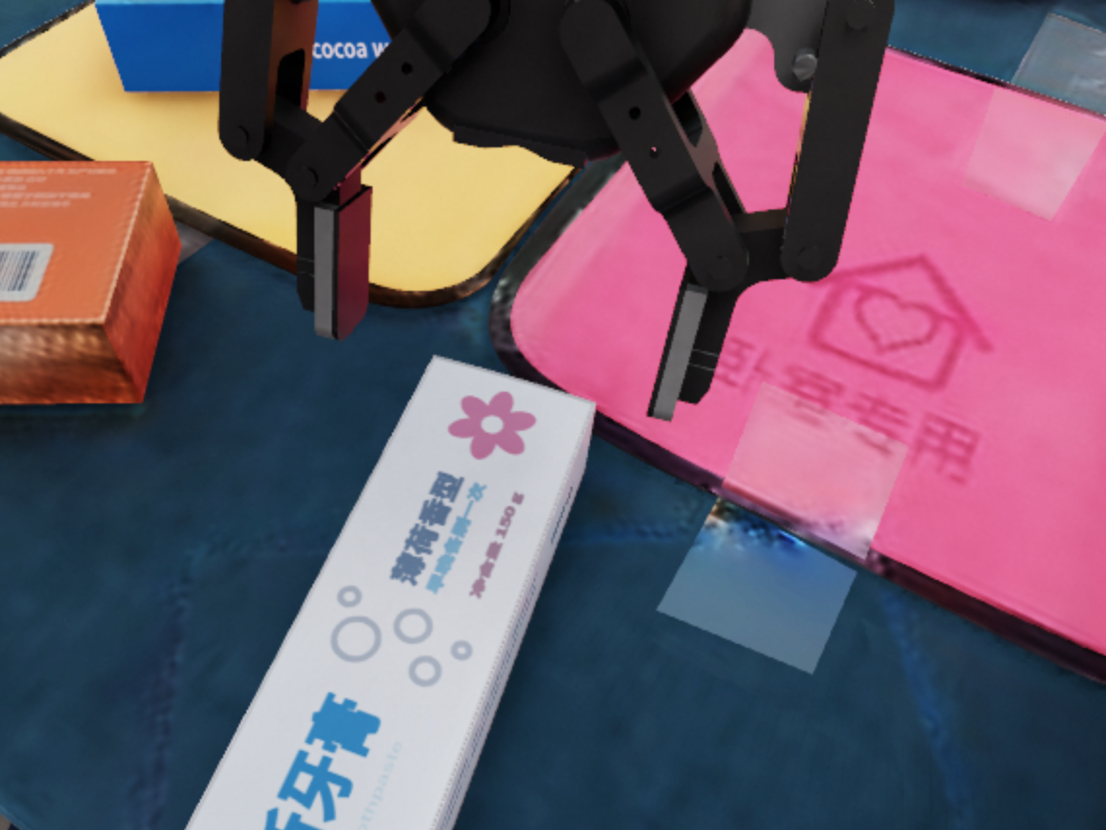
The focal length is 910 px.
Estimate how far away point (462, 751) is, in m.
0.232
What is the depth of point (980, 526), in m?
0.313
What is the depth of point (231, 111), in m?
0.217
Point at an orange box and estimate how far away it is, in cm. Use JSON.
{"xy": [66, 309], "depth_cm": 31.2}
